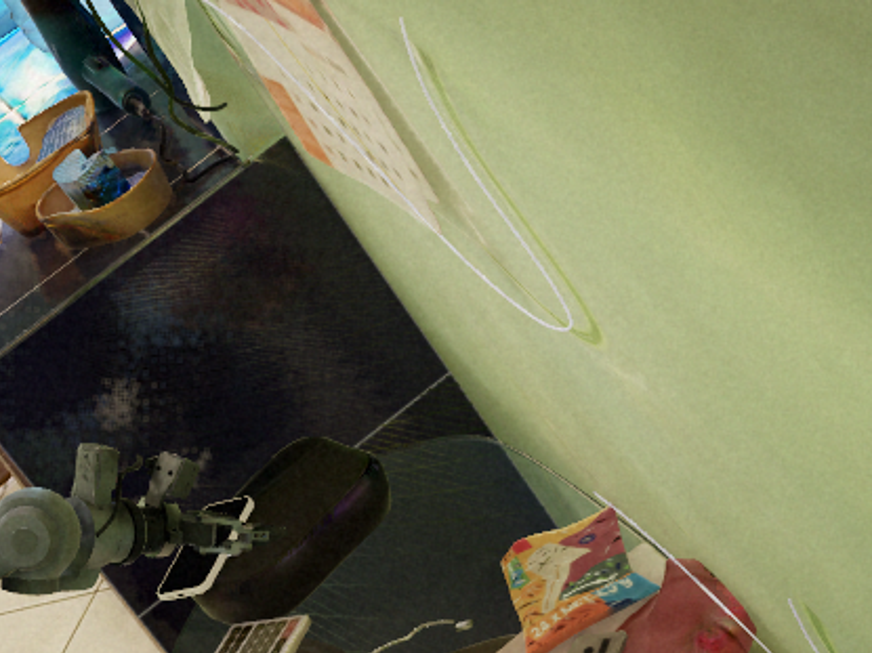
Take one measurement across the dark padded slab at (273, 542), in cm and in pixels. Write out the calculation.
Physical size ≈ 27.9 cm
Opposite edges: (206, 612), (363, 450)
Size in the image = √((363 − 206)² + (612 − 450)²) = 226 px
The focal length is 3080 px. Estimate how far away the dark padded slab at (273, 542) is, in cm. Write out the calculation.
Distance from the camera = focal length × physical size / size in the image = 3080 × 27.9 / 226 = 380.2 cm
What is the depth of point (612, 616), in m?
3.401
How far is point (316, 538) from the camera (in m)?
3.757
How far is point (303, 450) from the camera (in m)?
3.921
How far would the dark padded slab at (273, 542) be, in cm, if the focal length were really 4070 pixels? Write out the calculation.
Distance from the camera = focal length × physical size / size in the image = 4070 × 27.9 / 226 = 502.4 cm
